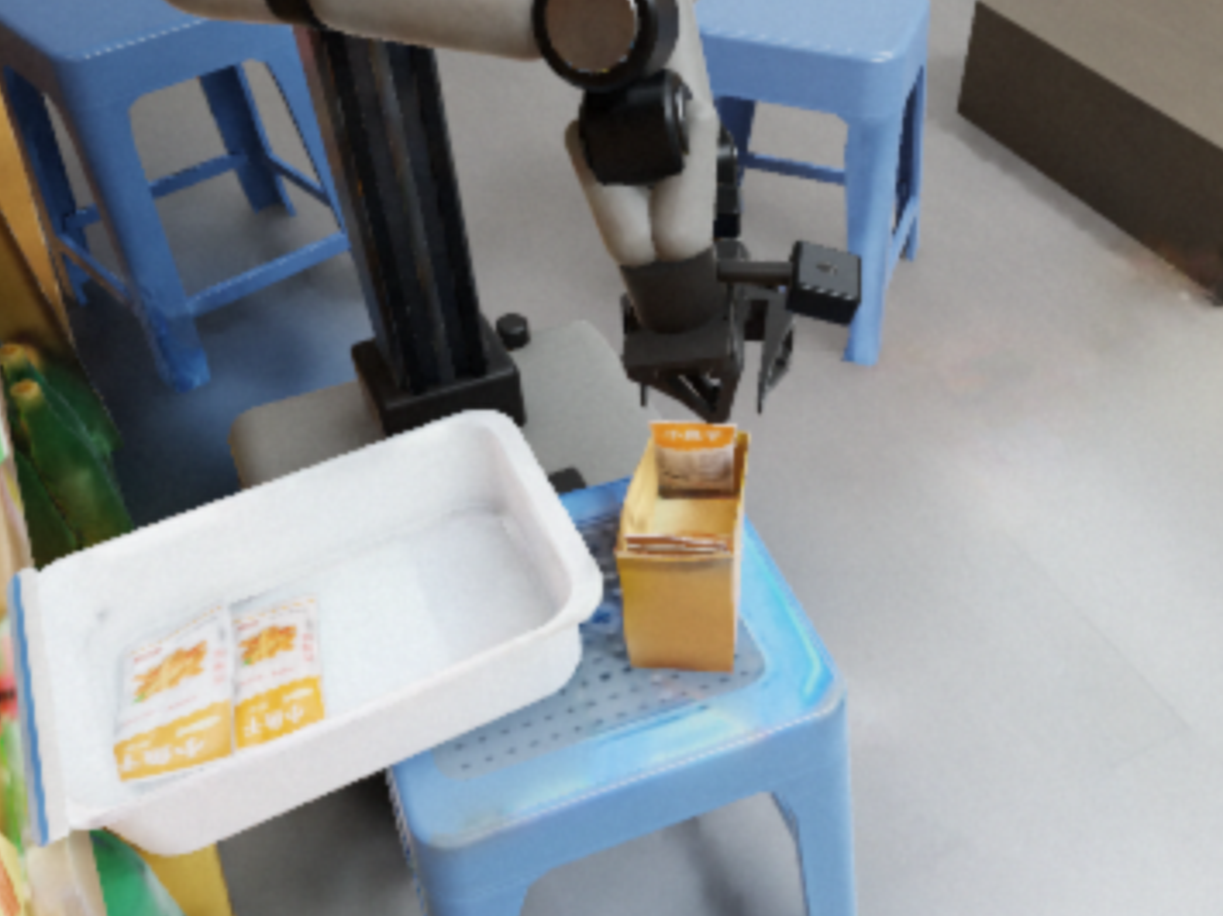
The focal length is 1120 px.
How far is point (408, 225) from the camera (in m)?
1.064
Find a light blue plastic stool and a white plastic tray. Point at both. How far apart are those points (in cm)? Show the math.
Light blue plastic stool: pixel (594, 766), depth ≈ 70.7 cm
White plastic tray: pixel (415, 597), depth ≈ 78.1 cm
Difference across the image ≈ 17.2 cm
Depth difference = 78.1 - 70.7 = 7.4 cm
Straight-line distance = sqrt(difference across the image^2 + depth difference^2) = sqrt(17.2^2 + 7.4^2) = 18.7 cm
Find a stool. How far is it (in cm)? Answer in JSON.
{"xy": [776, 32], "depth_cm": 146.4}
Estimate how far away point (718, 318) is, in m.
0.662
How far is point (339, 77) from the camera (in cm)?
93.8
